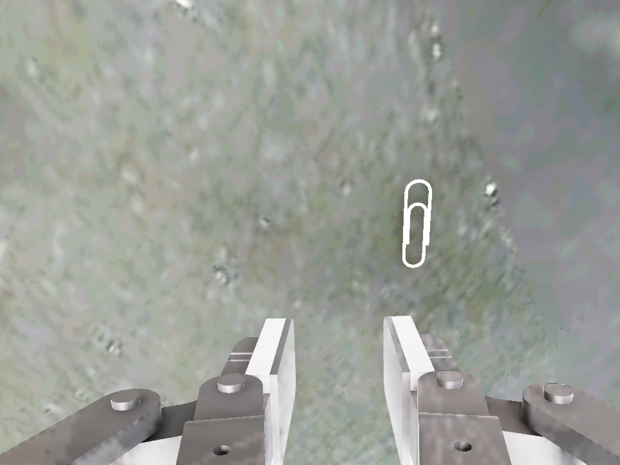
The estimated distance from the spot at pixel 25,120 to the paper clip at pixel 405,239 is 110 millimeters.
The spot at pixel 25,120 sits 163 millimeters from the camera.
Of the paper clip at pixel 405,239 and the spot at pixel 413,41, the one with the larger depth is the paper clip at pixel 405,239.
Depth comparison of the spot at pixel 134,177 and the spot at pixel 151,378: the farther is the spot at pixel 151,378.
